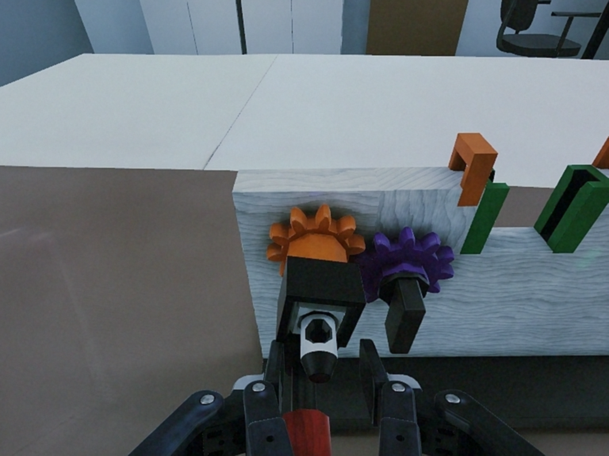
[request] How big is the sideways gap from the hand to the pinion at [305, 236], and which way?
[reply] 0.8 cm to the left
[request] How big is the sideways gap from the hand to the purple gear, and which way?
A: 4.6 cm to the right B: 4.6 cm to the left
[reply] A: 4.6 cm to the right
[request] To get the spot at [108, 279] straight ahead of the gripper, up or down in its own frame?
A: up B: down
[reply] B: down
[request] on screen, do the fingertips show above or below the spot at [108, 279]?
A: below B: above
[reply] A: below
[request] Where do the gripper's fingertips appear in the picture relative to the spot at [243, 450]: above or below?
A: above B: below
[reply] A: above
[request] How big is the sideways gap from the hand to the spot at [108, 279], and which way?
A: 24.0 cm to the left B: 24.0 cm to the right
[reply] A: 24.0 cm to the left
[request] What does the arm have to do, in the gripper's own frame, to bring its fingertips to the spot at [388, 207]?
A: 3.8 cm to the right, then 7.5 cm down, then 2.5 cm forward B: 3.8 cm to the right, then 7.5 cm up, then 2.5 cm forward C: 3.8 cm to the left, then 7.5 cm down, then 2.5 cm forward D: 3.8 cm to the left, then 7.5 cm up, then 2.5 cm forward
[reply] B: 3.8 cm to the right, then 7.5 cm up, then 2.5 cm forward
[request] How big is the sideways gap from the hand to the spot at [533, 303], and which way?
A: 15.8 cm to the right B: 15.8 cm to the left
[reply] A: 15.8 cm to the right
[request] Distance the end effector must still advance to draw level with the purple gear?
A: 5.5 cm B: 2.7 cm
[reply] B: 2.7 cm
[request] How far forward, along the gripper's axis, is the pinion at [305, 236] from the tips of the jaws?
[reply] 1.7 cm
